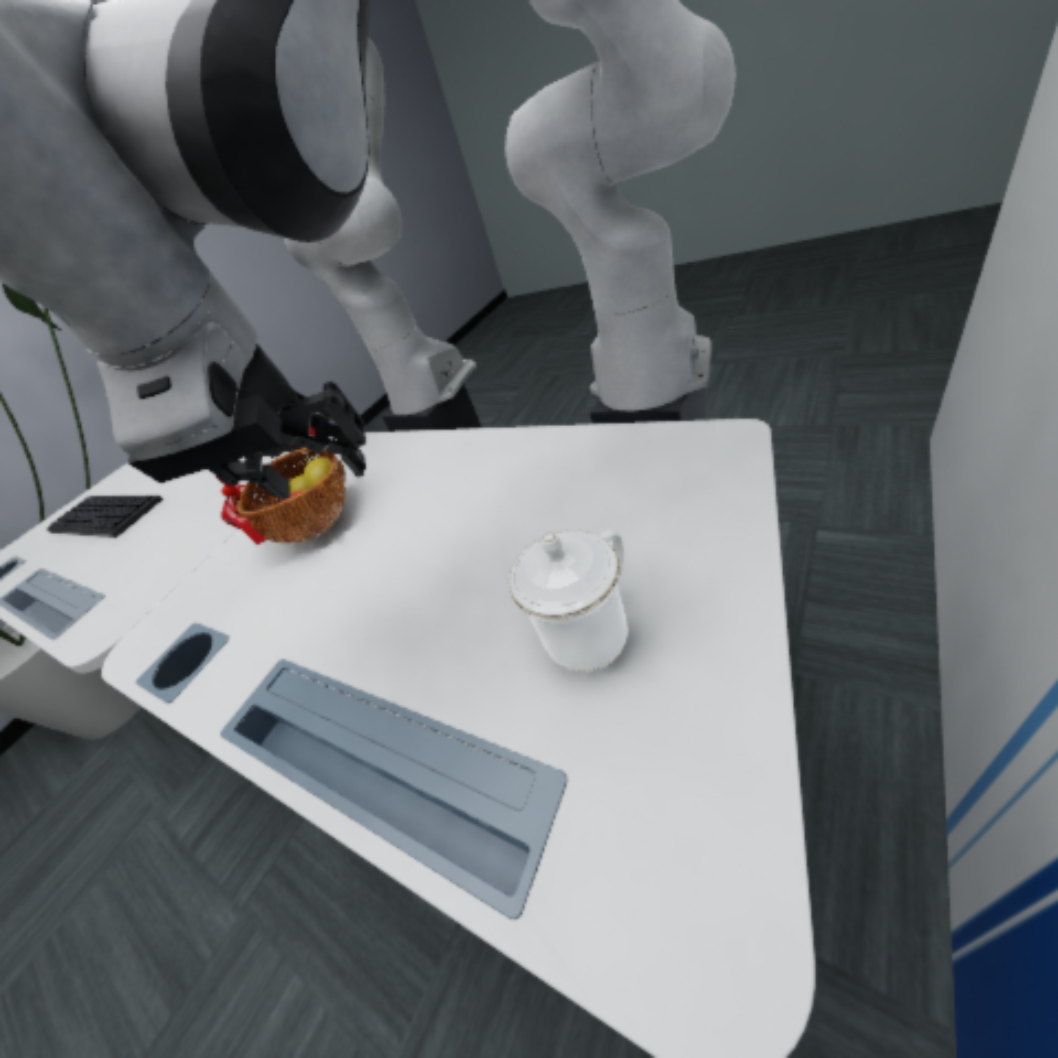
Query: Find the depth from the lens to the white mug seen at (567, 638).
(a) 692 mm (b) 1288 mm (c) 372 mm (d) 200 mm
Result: c
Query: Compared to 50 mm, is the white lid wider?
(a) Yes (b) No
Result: a
